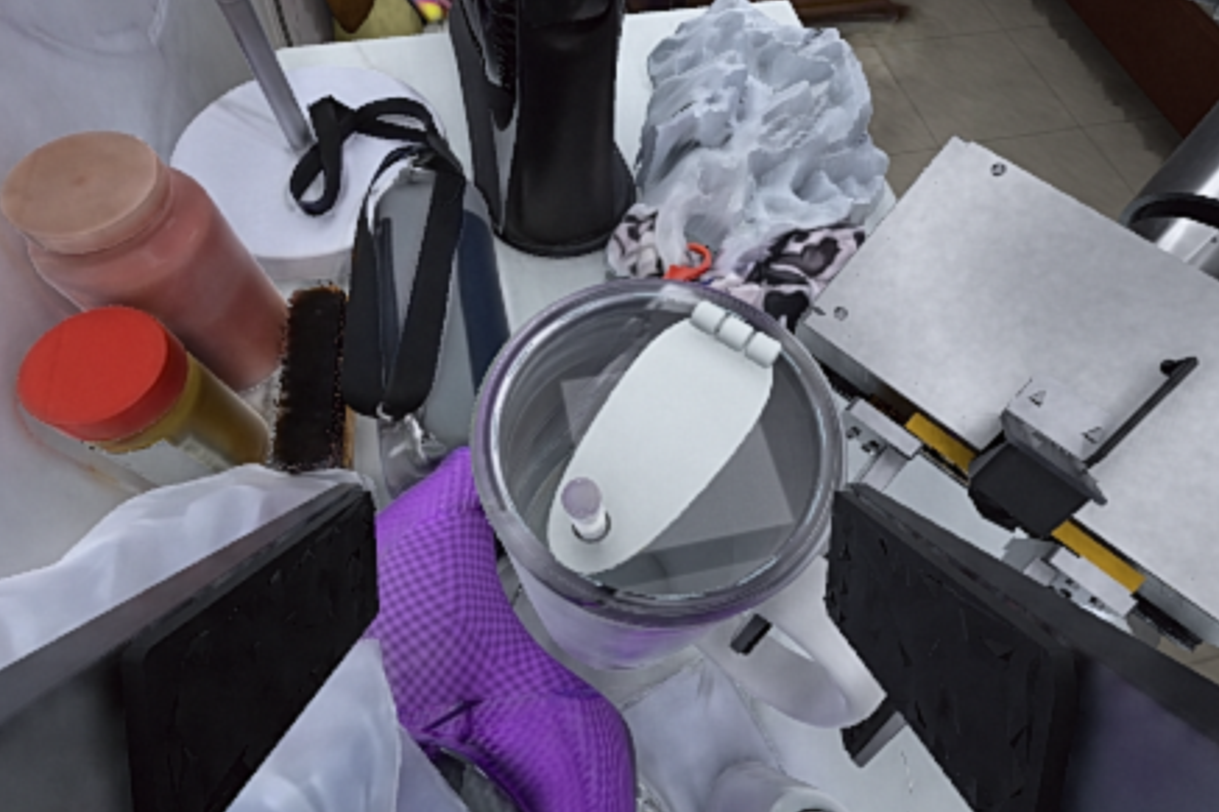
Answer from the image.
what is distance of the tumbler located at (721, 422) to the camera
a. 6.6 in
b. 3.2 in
a
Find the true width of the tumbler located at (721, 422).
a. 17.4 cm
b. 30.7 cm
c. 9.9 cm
c
